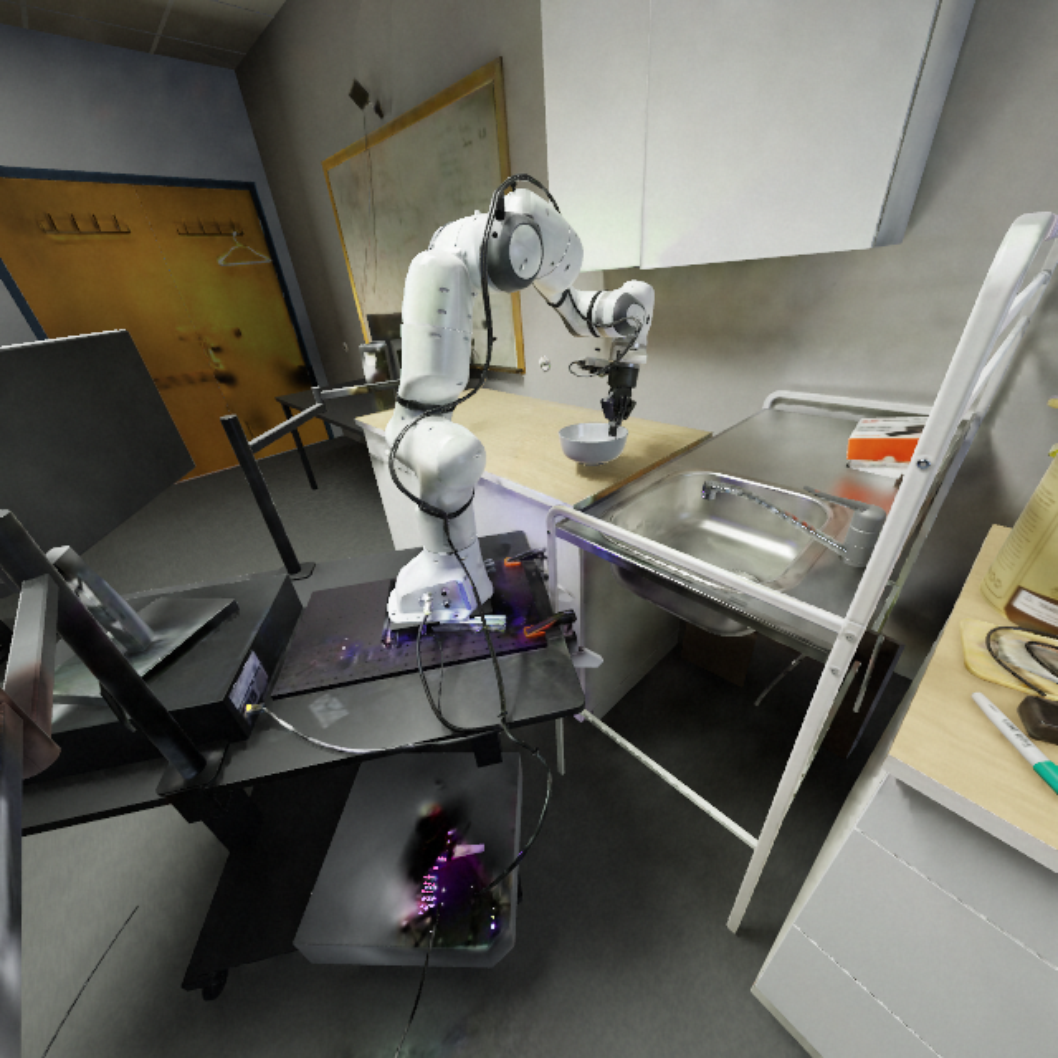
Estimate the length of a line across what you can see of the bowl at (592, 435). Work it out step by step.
Physical size ≈ 16.1 cm
Opposite edges: (560, 444), (626, 444)
Size in pixels = 626 - 560 = 66 px
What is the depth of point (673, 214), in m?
1.234
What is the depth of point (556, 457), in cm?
125.6
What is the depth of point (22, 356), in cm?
64.2
